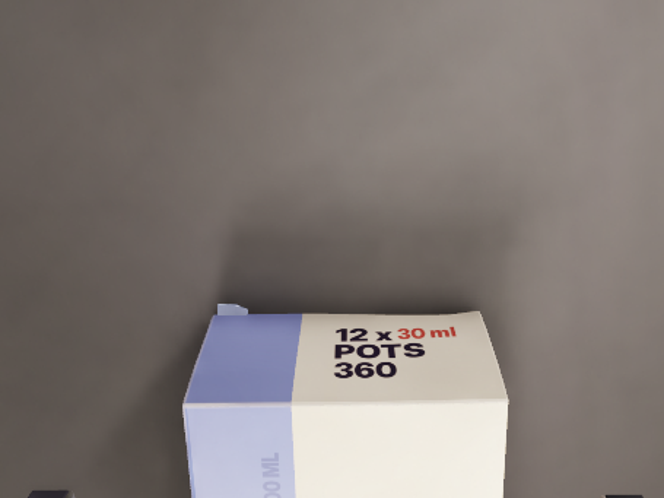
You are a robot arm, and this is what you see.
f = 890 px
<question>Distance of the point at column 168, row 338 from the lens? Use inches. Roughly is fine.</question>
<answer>9 inches</answer>
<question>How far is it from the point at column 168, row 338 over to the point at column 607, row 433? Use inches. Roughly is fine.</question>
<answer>5 inches</answer>
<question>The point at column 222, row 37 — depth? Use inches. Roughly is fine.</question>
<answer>8 inches</answer>
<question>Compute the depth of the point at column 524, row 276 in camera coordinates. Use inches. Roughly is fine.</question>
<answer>9 inches</answer>
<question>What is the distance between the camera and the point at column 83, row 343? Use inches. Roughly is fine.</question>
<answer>9 inches</answer>
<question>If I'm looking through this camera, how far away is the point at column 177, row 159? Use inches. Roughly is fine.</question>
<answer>9 inches</answer>
